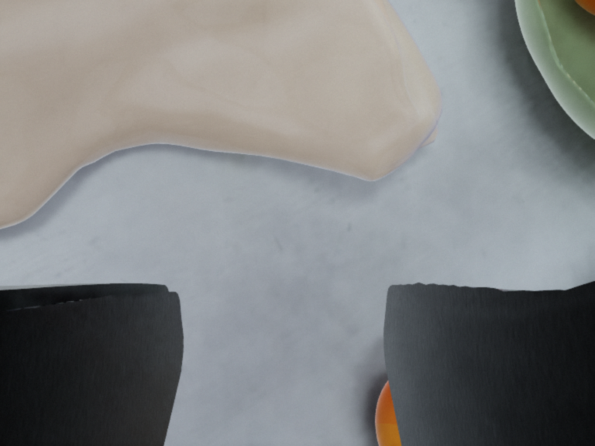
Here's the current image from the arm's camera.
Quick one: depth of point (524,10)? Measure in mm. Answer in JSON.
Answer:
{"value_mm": 287}
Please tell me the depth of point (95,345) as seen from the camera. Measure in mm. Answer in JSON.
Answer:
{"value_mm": 61}
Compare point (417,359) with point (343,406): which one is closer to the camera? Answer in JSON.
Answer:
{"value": "point (417,359)"}
